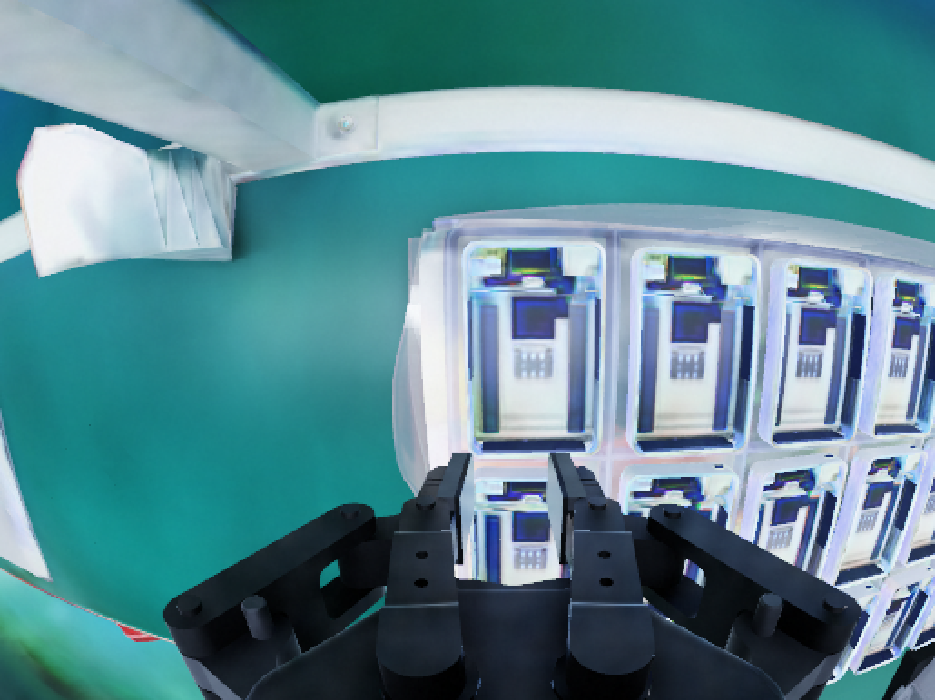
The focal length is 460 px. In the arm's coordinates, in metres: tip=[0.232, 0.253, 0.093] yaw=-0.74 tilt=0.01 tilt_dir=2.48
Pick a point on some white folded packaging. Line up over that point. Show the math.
White folded packaging: pixel (126, 205)
Going straight down, the gripper lands at: (512, 410)
Gap right in the image ≈ -0.205 m
Gap up in the image ≈ 0.120 m
Image right, in the arm's axes = (cos(yaw), sin(yaw)) = (cos(-0.74), sin(-0.74)) = (0.738, -0.674)
Image up, in the arm's axes = (-sin(yaw), cos(yaw)) = (0.674, 0.738)
Move = gap right × image right + gap up × image up = -0.205 × (0.738, -0.674) + 0.120 × (0.674, 0.738) = (-0.070, 0.227) m
Target = tip + move = (0.232, 0.253) + (-0.070, 0.227) = (0.162, 0.480) m
Length of the move = √((-0.070)² + 0.227²) = 0.238 m
Lined up before moving (within 0.02 m)? 0.238 ≥ 0.02, so no
